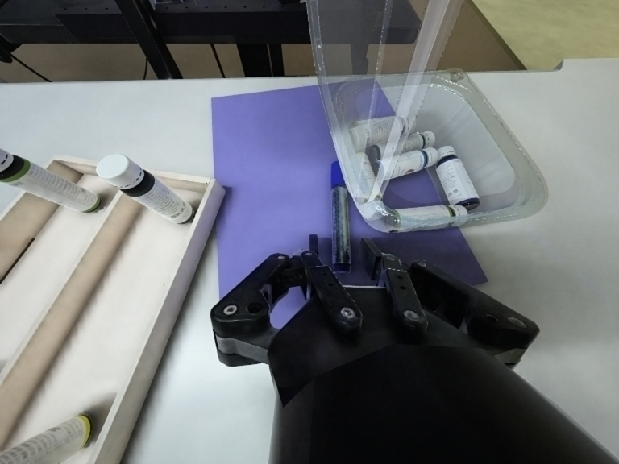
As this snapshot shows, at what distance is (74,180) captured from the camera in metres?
0.21

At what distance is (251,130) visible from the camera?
0.806 feet

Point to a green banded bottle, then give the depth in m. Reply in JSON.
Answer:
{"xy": [66, 196], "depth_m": 0.171}

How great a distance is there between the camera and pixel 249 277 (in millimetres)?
96

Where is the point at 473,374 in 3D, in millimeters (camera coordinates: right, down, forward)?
(31, 27, 35)

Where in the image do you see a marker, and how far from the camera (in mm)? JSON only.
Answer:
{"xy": [342, 221], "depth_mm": 181}

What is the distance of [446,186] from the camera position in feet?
0.66

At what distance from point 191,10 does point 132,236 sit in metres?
0.36

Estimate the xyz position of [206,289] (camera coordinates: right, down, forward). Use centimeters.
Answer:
(-9.9, 5.6, 17.5)

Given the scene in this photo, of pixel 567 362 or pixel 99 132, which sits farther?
pixel 99 132

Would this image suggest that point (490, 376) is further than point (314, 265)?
No

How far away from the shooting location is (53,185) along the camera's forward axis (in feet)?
0.53

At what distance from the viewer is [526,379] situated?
0.15 m

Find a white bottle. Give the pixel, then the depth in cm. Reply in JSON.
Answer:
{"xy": [447, 165], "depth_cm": 20.2}

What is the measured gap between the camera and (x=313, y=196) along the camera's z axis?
0.21 meters

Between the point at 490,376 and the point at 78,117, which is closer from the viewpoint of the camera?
the point at 490,376

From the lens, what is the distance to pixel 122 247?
0.604ft

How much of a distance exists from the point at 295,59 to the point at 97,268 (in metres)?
2.00

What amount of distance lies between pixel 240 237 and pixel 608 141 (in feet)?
1.70

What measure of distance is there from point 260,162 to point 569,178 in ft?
1.29
